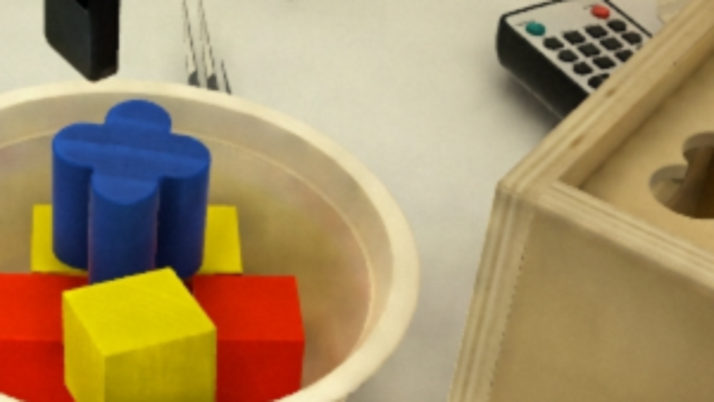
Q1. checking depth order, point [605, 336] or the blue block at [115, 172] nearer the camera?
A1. Point [605, 336].

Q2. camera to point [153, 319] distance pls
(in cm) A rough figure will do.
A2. 47cm.

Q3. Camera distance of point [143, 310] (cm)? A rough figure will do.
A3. 47cm.

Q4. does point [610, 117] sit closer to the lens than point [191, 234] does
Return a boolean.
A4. True

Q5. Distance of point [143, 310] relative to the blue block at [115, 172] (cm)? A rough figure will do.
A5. 5cm.

